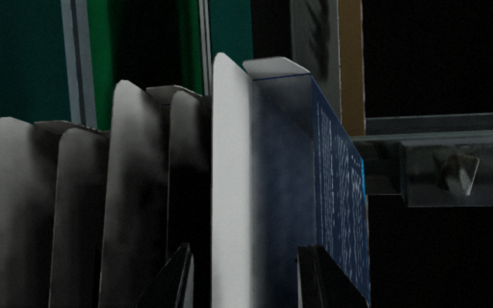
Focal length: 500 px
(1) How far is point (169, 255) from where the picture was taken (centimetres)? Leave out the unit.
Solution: 12.0
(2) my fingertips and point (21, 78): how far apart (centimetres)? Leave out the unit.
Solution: 29.2
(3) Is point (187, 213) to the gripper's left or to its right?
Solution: left
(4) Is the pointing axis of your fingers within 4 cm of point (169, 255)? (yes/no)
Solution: Yes.
